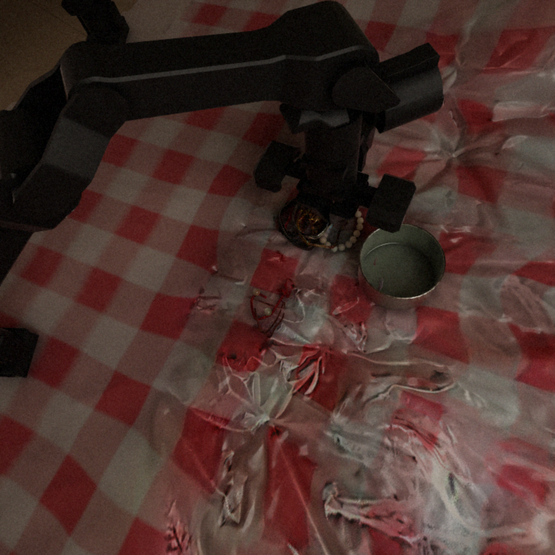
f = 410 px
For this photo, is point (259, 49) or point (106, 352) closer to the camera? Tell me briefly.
Point (259, 49).
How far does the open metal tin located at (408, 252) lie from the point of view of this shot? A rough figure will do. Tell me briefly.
Roughly 22 inches from the viewpoint.
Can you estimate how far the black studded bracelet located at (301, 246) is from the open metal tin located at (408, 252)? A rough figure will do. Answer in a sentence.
It comes to 6 inches.
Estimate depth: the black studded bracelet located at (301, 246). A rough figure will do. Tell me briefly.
About 22 inches.
